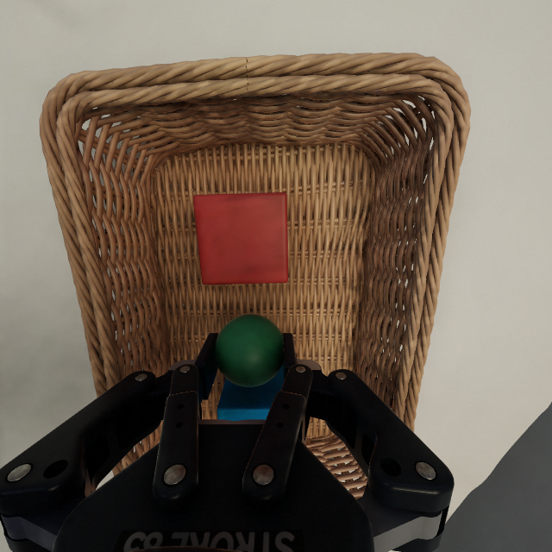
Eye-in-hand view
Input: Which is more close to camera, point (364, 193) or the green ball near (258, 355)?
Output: I'd say the green ball near (258, 355).
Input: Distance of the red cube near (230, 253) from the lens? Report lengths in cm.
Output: About 14.7 cm.
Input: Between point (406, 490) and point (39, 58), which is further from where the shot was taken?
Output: My answer is point (39, 58).
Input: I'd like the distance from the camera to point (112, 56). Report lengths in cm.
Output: 17.1 cm or so.
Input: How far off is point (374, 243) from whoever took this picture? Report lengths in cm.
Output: The depth is 18.6 cm.
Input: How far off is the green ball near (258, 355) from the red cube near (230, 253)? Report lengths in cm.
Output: 5.9 cm or so.
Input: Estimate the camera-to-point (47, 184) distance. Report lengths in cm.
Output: Roughly 19.3 cm from the viewpoint.
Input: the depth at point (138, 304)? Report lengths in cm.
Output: Roughly 18.2 cm.
